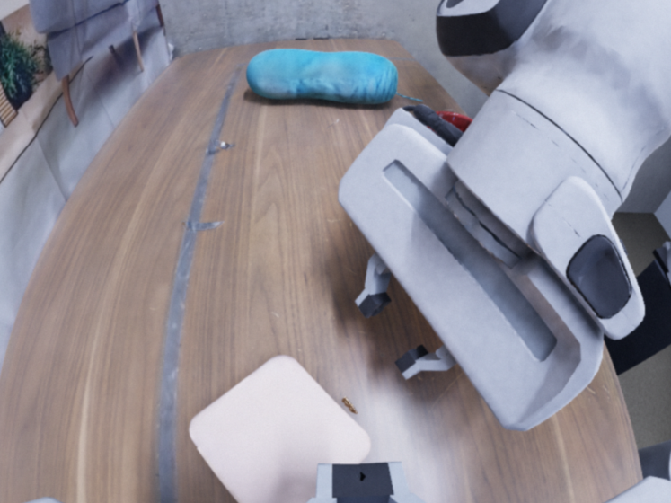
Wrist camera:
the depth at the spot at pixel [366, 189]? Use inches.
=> 8.1 in
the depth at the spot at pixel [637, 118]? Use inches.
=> 3.1 in
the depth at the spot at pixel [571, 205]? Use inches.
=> 3.9 in
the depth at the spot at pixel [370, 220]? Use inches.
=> 8.0 in
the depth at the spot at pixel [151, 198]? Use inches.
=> 15.4 in
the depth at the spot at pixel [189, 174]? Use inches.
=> 16.6 in
